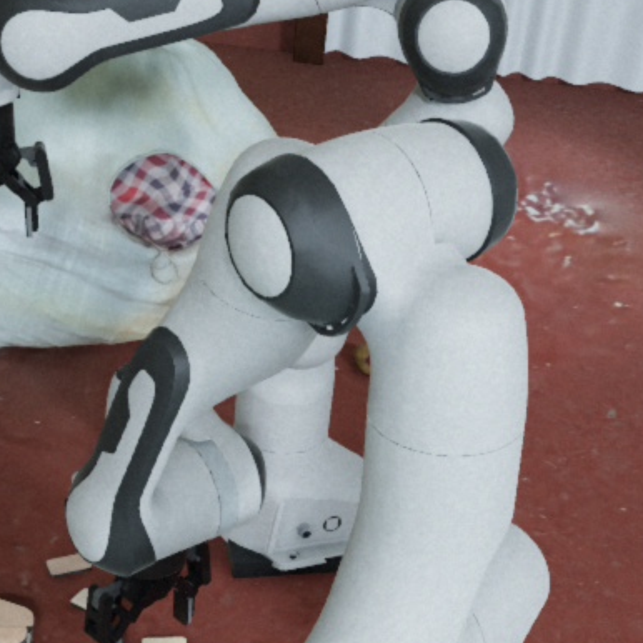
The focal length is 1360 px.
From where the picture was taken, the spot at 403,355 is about 0.88 meters away.
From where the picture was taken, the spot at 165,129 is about 1.90 meters away.
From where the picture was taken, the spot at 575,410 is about 1.98 meters away.
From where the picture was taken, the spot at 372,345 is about 0.91 meters away.
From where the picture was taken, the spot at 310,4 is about 1.35 meters away.
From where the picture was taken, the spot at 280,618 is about 1.54 meters away.
